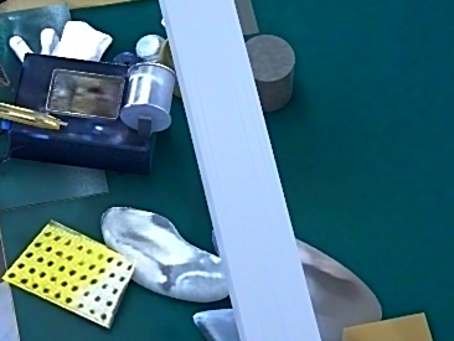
the yellow perforated slab width:
0.10 m.
the yellow perforated slab estimated length:
0.15 m.
